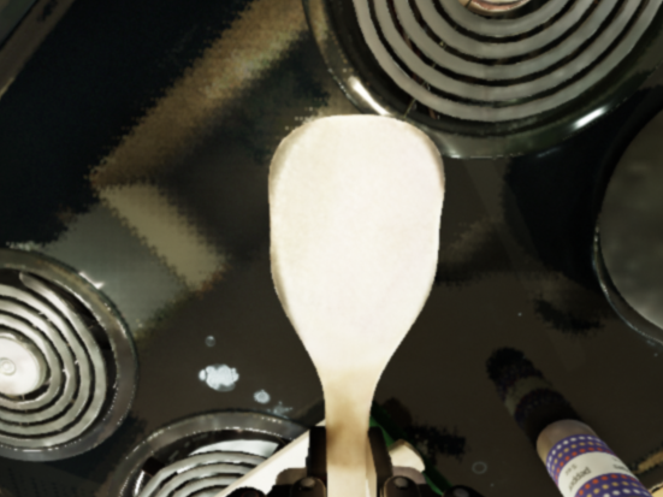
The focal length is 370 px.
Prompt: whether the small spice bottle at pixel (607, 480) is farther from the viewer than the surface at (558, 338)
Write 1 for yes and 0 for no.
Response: 0

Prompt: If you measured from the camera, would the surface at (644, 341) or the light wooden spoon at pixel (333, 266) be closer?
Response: the light wooden spoon at pixel (333, 266)

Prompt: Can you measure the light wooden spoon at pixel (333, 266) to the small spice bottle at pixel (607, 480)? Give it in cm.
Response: 24.1 centimeters

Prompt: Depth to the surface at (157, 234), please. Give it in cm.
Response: 26.8 centimeters

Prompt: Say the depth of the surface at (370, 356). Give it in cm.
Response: 15.1 centimeters

